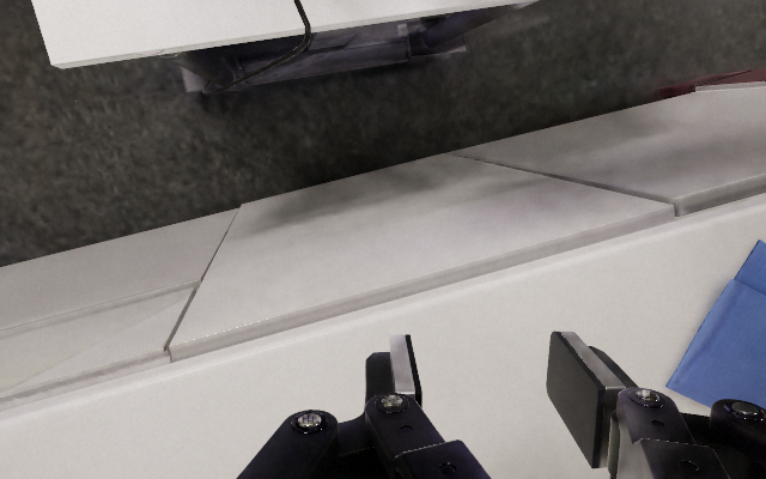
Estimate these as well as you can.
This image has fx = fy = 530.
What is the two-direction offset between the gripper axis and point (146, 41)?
Left: 219 millimetres; up: 133 millimetres
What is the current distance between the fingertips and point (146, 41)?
412 millimetres
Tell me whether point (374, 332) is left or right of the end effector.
Left
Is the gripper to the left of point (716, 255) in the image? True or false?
True
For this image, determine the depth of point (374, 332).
382 millimetres
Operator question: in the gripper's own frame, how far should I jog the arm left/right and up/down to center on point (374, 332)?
Left: 31 millimetres; down: 78 millimetres
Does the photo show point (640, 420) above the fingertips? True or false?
False
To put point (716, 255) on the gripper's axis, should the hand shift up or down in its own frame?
Down
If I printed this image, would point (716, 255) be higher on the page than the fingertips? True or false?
True
